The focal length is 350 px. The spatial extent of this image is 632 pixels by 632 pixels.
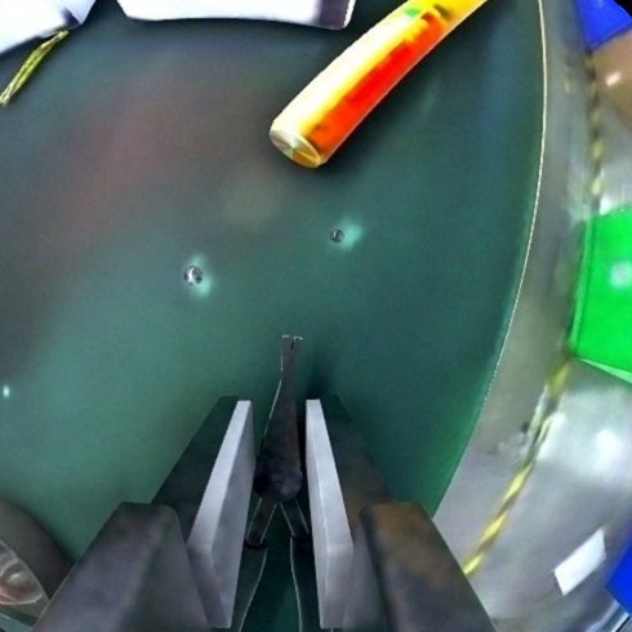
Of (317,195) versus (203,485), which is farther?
(317,195)

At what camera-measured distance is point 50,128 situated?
8.5 cm

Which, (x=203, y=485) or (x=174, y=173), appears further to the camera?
(x=174, y=173)

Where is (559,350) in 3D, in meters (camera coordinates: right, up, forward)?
(0.745, -0.065, 0.890)

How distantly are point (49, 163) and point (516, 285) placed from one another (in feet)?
0.51

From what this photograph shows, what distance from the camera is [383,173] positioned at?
9.5 centimetres

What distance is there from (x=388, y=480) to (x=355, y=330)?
48 mm

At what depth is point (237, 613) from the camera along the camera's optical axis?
7.1cm

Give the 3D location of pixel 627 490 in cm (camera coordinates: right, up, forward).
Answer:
(141.0, -65.1, 96.3)

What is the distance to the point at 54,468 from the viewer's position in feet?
0.29

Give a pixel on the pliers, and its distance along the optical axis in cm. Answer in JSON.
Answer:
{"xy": [275, 484], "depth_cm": 7.5}

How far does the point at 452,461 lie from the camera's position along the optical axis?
100 mm

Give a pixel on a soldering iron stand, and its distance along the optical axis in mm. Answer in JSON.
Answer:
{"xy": [1, 570], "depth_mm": 66}

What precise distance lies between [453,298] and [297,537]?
0.08 meters

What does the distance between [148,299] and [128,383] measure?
0.03 m

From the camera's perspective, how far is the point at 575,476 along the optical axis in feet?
3.03

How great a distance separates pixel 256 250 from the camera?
93mm

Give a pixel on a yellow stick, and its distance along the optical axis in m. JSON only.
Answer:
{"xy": [341, 96], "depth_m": 0.076}

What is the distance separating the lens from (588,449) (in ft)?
3.02
